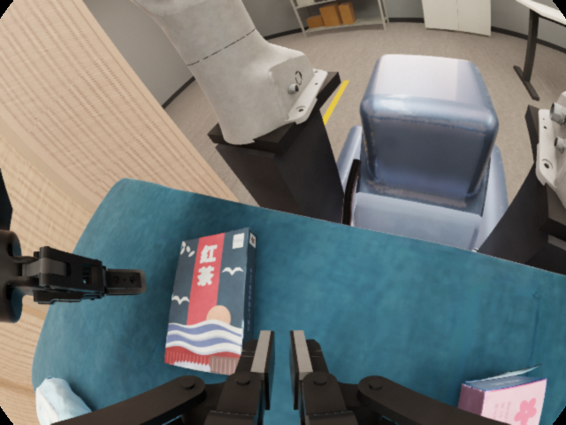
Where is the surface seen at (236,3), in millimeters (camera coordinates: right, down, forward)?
(-57, -256, 206)

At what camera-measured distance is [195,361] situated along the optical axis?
18.0 cm

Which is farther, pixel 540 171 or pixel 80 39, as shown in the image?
pixel 80 39

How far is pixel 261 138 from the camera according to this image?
324mm

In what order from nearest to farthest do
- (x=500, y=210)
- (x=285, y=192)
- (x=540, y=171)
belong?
(x=540, y=171) < (x=285, y=192) < (x=500, y=210)

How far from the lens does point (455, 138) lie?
0.240 m

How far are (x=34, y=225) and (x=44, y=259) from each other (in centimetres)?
86.6

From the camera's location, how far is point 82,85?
0.542 meters

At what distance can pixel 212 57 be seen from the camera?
0.238m

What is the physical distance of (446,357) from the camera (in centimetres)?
12.8

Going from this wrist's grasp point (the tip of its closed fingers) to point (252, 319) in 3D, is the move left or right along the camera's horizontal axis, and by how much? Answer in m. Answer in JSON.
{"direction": "left", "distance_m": 0.028}

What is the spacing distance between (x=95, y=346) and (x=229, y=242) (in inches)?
12.37

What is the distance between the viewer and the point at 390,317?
16.5 cm

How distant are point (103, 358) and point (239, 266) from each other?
0.287 meters

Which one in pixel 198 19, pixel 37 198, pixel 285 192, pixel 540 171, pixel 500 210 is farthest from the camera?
pixel 37 198

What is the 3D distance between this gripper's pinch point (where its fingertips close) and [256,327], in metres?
0.109

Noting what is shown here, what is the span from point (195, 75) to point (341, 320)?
0.337 m

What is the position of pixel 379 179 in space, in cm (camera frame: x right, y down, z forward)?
(16.9, -5.8, 38.7)

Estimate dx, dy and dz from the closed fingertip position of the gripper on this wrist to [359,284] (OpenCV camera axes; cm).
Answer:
(6.7, -0.7, 8.9)

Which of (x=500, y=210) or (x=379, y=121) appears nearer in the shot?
(x=379, y=121)

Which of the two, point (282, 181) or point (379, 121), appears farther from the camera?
point (282, 181)

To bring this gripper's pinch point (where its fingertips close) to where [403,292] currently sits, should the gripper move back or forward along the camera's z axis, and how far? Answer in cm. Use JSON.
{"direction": "forward", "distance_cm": 7.0}

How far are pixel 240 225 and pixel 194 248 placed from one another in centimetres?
6.2

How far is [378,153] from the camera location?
13.27 inches

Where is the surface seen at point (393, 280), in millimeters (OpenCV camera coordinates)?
(95, 58, 181)

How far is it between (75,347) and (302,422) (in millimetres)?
483

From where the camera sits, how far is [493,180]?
0.497 metres
